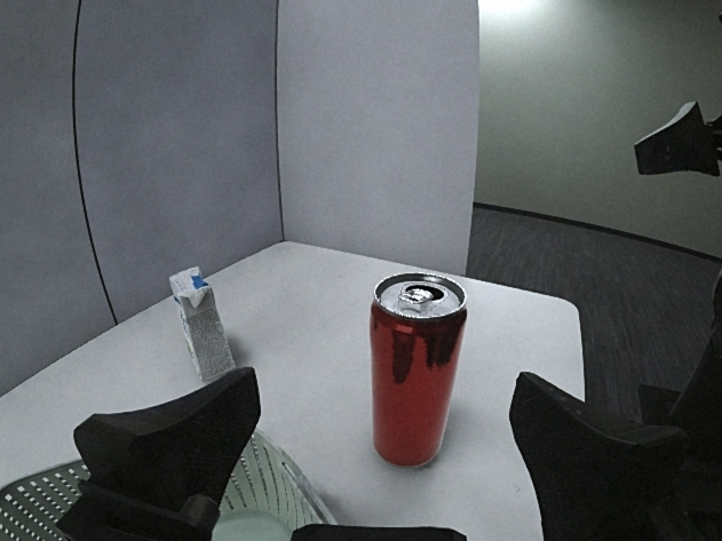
[INFO] closest between the red drink can seen at (399, 323) and the spot at pixel (216, 81): the red drink can seen at (399, 323)
[INFO] direct distance the spot at pixel (230, 332)–the red drink can seen at (399, 323): 0.306 metres
[INFO] Euclidean distance the spot at pixel (161, 85) to the spot at pixel (335, 145): 0.324 metres
[INFO] farther target (the spot at pixel (521, 479), the spot at pixel (334, 303)): the spot at pixel (334, 303)
[INFO] true distance the spot at pixel (521, 479) to the spot at pixel (40, 206): 0.596 metres
